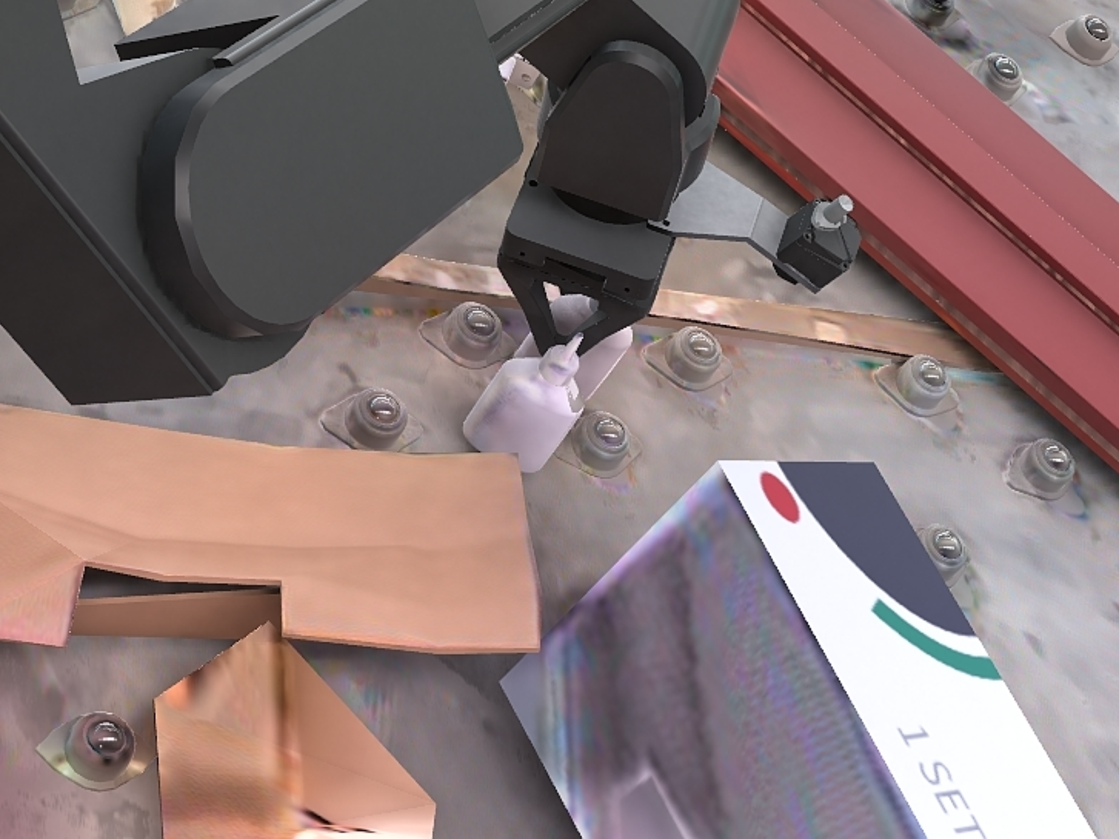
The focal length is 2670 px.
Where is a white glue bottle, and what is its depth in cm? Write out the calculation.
Position in the image: (537, 404)
Endpoints: (498, 371), (575, 422)
Size in pixels = sqrt((575 - 498)**2 + (422 - 371)**2) = 92 px
Actual size ~ 4.0 cm
Distance = focal length * actual size / size in pixels = 2670 * 4.0 / 92 = 116.1 cm
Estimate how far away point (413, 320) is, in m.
1.199
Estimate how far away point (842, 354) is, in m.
1.300
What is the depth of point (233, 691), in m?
1.017
